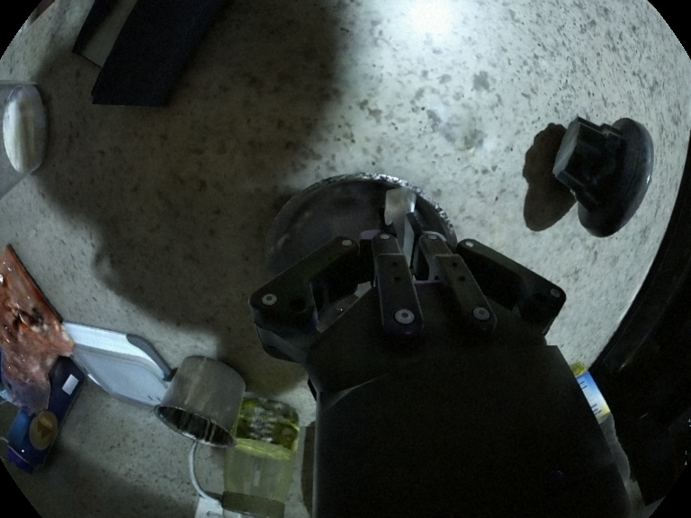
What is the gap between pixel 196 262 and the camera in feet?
0.697

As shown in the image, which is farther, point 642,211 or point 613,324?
point 613,324

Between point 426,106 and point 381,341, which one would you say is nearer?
point 381,341

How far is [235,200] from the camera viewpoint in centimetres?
18.4

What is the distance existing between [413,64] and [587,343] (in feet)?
1.436

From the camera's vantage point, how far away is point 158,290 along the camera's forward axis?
0.755 feet

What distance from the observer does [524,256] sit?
20.9cm

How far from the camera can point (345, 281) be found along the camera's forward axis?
13.0 centimetres

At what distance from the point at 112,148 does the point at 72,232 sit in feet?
0.425

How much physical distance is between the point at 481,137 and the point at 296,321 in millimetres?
166

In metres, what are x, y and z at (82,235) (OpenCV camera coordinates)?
(-0.278, -0.025, 0.195)

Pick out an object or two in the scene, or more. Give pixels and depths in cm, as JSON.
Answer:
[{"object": "glass pitcher", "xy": [266, 442], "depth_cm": 26.9}, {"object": "plastic bag", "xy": [45, 342], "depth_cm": 24.2}, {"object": "metallic cup", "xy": [193, 390], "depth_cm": 23.6}, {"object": "dark blue water bottle", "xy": [63, 391], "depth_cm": 28.7}, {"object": "black lid", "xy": [592, 175], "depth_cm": 11.8}, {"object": "lidded food container", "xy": [136, 370], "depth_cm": 30.4}]

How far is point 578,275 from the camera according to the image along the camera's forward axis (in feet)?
0.727

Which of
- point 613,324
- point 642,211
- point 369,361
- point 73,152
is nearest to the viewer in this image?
point 369,361

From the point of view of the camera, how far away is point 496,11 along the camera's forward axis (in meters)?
0.108

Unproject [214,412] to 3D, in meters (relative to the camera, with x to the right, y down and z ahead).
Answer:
(-0.135, 0.159, 0.232)

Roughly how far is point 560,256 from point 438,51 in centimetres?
21.2

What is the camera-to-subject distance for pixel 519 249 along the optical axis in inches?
8.08
